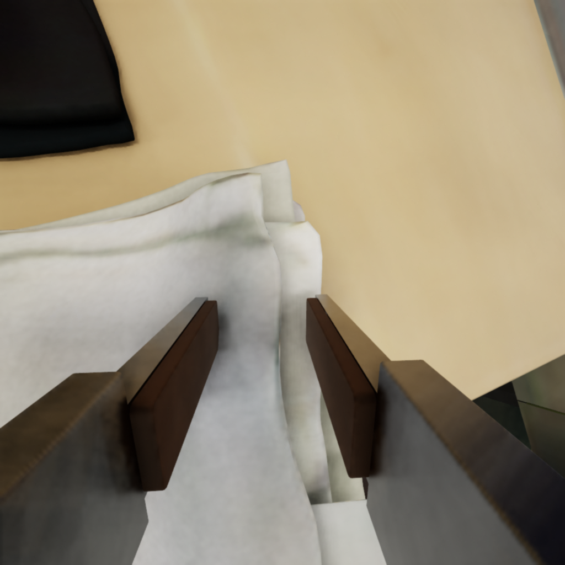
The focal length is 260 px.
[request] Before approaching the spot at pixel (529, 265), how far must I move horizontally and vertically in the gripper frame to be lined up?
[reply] Right 295 mm, then down 21 mm
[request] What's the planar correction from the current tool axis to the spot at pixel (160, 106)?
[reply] Left 80 mm, then up 115 mm
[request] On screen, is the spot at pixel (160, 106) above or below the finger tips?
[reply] Above
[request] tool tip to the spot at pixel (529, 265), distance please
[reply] 352 mm
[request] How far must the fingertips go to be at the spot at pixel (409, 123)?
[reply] 288 mm
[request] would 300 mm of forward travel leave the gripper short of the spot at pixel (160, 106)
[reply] No
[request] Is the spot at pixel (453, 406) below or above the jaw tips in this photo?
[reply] Below
